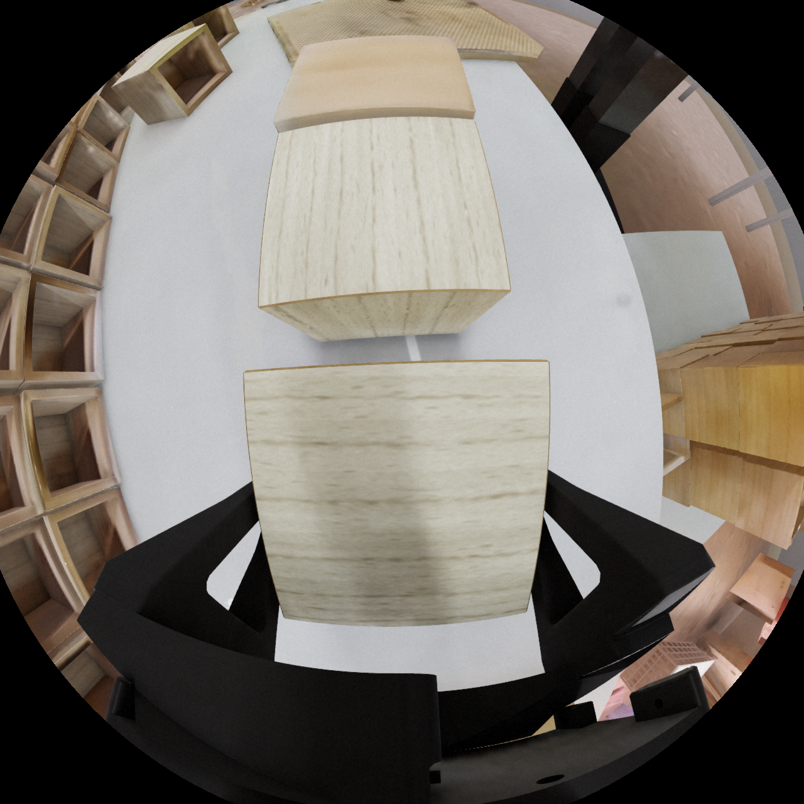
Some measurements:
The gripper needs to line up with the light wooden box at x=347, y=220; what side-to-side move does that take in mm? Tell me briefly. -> Roughly 17 millimetres left for the light wooden box at x=347, y=220.
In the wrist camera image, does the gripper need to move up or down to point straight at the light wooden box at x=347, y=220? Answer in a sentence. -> The answer is up.
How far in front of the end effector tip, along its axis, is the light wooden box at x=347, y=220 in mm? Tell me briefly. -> Still 26 millimetres.
